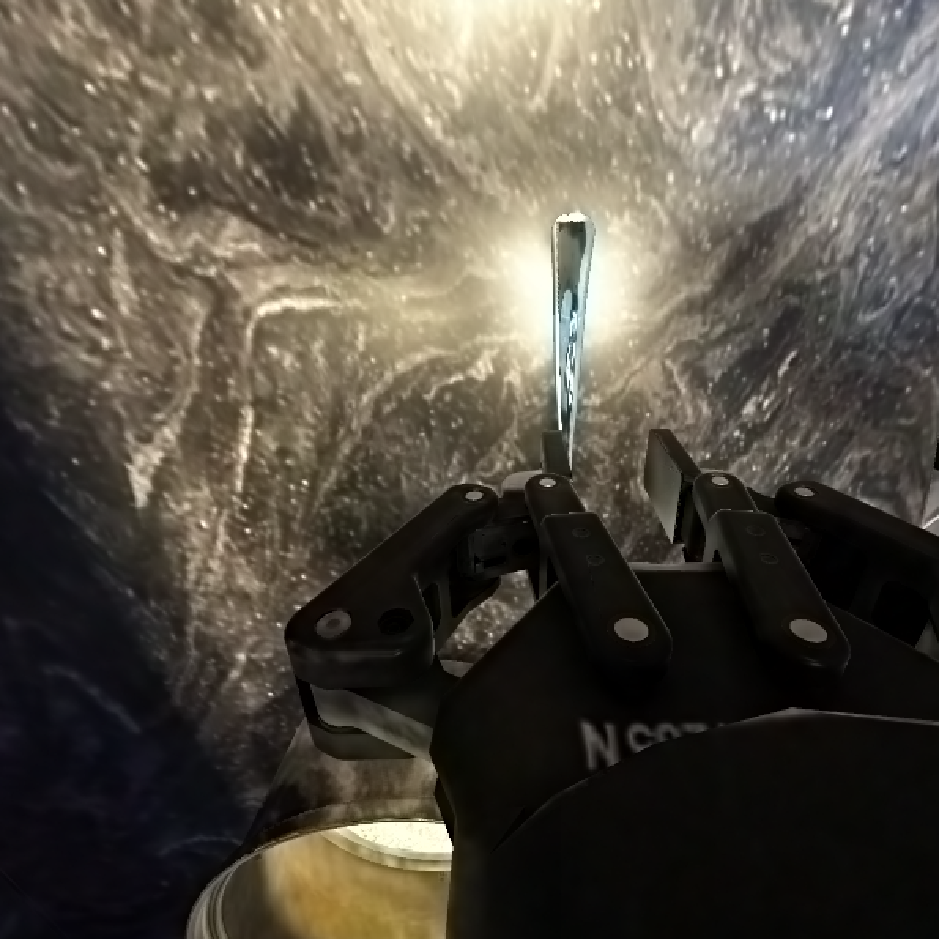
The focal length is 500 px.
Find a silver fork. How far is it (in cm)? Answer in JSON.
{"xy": [582, 235], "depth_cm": 18.8}
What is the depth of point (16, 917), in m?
0.339
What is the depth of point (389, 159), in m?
0.181
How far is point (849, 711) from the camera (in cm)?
6.9
